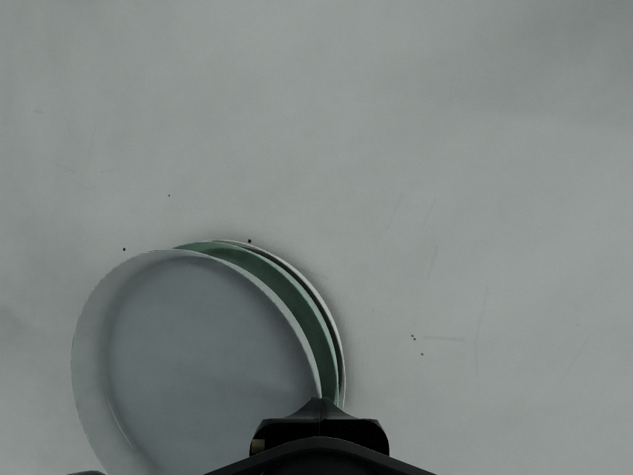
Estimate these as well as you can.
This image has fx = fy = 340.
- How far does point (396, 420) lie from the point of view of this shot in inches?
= 9.2
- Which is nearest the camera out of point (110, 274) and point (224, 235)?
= point (110, 274)
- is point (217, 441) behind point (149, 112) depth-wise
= no
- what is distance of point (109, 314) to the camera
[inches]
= 9.8
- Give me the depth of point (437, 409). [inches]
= 8.8
